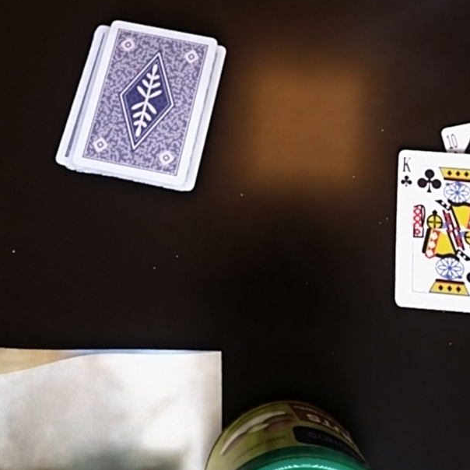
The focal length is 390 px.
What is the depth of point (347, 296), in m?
0.215
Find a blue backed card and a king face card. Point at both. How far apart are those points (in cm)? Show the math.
Blue backed card: at (122, 138), depth ≈ 21.5 cm
King face card: at (451, 219), depth ≈ 21.9 cm
Difference in the image plane ≈ 19.0 cm
Depth difference = 21.9 - 21.5 = 0.4 cm
Total distance = √(difference in the image plane² + depth difference²) = √(19.0² + 0.4²) = 19.0 cm
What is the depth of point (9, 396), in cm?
19.4
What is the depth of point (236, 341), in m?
0.212
